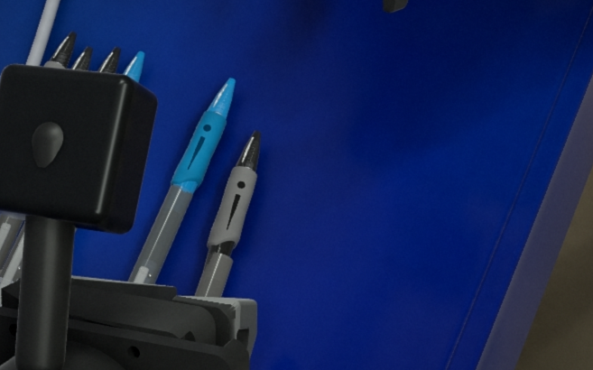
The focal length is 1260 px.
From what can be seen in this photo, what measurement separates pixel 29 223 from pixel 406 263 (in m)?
0.181

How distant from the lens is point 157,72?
1.829 feet

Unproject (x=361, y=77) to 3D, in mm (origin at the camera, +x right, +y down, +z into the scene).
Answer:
(27, -45, 529)

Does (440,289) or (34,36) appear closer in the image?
(440,289)

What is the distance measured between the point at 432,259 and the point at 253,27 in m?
0.143

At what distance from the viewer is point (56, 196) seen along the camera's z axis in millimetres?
337

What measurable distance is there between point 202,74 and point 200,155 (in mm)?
50

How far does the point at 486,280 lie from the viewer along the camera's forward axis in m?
0.470

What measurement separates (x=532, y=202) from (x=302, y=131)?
0.328ft

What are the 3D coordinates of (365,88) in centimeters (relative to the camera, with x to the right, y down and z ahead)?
(2.8, -4.0, 52.6)

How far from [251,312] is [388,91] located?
124 mm

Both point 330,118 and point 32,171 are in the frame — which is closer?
point 32,171

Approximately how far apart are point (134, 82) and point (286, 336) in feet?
0.544

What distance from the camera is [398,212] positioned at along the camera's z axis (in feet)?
1.618

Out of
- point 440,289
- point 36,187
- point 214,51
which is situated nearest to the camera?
point 36,187

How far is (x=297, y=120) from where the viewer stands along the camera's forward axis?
52.6 cm

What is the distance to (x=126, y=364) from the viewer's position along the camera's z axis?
0.364 meters

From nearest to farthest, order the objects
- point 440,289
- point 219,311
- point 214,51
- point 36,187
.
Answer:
point 36,187, point 219,311, point 440,289, point 214,51

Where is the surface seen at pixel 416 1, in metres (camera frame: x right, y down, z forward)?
(0.051, -0.079, 0.542)

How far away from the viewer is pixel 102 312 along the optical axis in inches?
15.10

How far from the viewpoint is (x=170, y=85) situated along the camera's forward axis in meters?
0.552

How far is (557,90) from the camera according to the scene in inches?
19.86

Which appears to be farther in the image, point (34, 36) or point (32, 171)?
point (34, 36)
